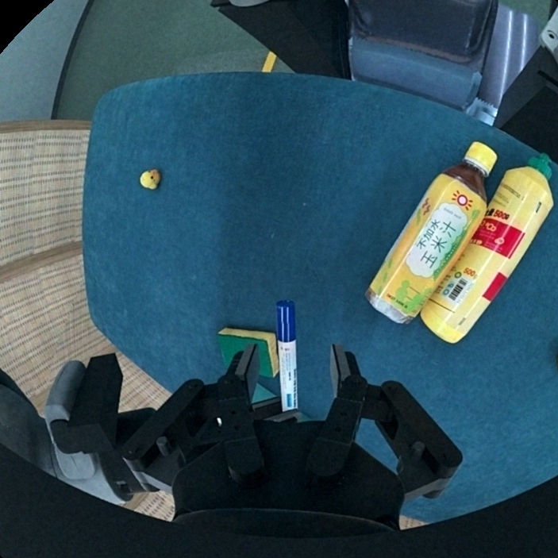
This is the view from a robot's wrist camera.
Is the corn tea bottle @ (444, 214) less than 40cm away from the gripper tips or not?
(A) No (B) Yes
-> (B)
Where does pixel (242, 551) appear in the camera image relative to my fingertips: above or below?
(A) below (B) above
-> (A)
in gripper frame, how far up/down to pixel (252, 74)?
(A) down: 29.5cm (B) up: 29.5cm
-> (B)
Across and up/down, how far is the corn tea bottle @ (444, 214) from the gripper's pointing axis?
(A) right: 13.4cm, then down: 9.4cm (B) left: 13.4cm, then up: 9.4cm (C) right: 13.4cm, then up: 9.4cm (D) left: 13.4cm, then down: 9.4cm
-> (C)
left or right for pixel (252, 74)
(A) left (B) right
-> (A)
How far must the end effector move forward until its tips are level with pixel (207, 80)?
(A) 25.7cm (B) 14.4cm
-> (A)
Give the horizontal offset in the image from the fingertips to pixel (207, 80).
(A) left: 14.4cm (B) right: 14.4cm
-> (A)
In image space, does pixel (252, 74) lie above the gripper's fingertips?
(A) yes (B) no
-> (A)
